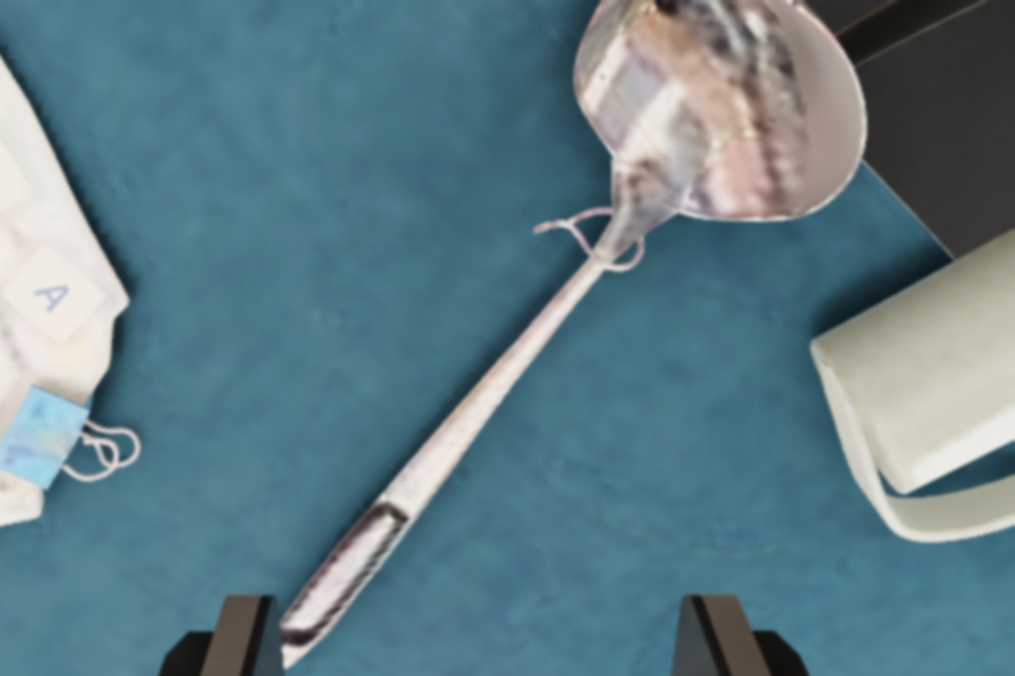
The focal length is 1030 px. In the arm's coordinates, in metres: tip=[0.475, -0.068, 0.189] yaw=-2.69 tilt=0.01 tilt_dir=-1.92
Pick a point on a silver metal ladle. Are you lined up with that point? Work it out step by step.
Silver metal ladle: pixel (693, 130)
Spot straight below the gripper: (453, 257)
Error right in the image ≈ 0.065 m
Error up in the image ≈ 0.038 m
Image right, in the arm's axes = (cos(yaw), sin(yaw)) = (cos(-2.69), sin(-2.69)) = (-0.900, -0.436)
Image up, in the arm's axes = (-sin(yaw), cos(yaw)) = (0.436, -0.900)
Move = error right × image right + error up × image up = 0.065 × (-0.900, -0.436) + 0.038 × (0.436, -0.900) = (-0.042, -0.063) m
Target = tip + move = (0.475, -0.068) + (-0.042, -0.063) = (0.433, -0.131) m
Length of the move = √((-0.042)² + (-0.063)²) = 0.076 m
Lined up (within 0.02 m)? 0.076 ≥ 0.02, so no
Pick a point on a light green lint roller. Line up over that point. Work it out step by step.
Light green lint roller: pixel (904, 406)
Spot straight below the gripper: (453, 257)
Error right in the image ≈ 0.121 m
Error up in the image ≈ -0.026 m
Image right, in the arm's axes = (cos(yaw), sin(yaw)) = (cos(-2.69), sin(-2.69)) = (-0.900, -0.436)
Image up, in the arm's axes = (-sin(yaw), cos(yaw)) = (0.436, -0.900)
Move = error right × image right + error up × image up = 0.121 × (-0.900, -0.436) + (-0.026) × (0.436, -0.900) = (-0.120, -0.029) m
Target = tip + move = (0.475, -0.068) + (-0.120, -0.029) = (0.355, -0.097) m
Length of the move = √((-0.120)² + (-0.029)²) = 0.123 m
Lined up before the move (within 0.02 m)? 0.123 ≥ 0.02, so no
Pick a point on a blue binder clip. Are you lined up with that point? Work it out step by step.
Blue binder clip: pixel (36, 431)
Spot straight below the gripper: (453, 257)
Error right in the image ≈ -0.126 m
Error up in the image ≈ -0.046 m
Image right, in the arm's axes = (cos(yaw), sin(yaw)) = (cos(-2.69), sin(-2.69)) = (-0.900, -0.436)
Image up, in the arm's axes = (-sin(yaw), cos(yaw)) = (0.436, -0.900)
Move = error right × image right + error up × image up = -0.126 × (-0.900, -0.436) + (-0.046) × (0.436, -0.900) = (0.093, 0.096) m
Target = tip + move = (0.475, -0.068) + (0.093, 0.096) = (0.568, 0.028) m
Length of the move = √(0.093² + 0.096²) = 0.134 m
Lined up (within 0.02 m)? 0.134 ≥ 0.02, so no
